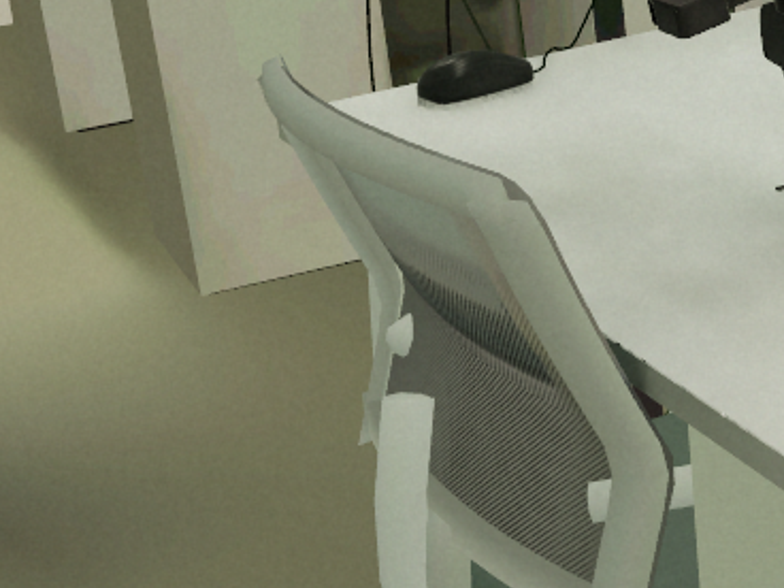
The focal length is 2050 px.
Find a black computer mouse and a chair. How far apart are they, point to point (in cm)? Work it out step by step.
Black computer mouse: pixel (497, 67), depth ≈ 198.7 cm
Chair: pixel (559, 452), depth ≈ 151.1 cm
Difference in the image plane ≈ 33.1 cm
Depth difference = 198.7 - 151.1 = 47.6 cm
Distance = √(difference in the image plane² + depth difference²) = √(33.1² + 47.6²) = 58.0 cm
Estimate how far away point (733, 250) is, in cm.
154.4
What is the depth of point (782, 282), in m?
1.476
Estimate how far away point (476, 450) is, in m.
1.611
